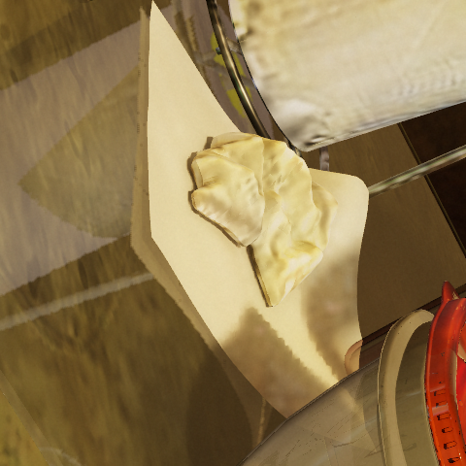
the crumpled tissue - width (centimeters)	7.0
Euclidean distance the crumpled tissue at (x=268, y=201) to the paper towel holder at (x=226, y=44) (centimeters)	9.2
range to the paper towel holder at (x=226, y=44) (centimeters)	95.0
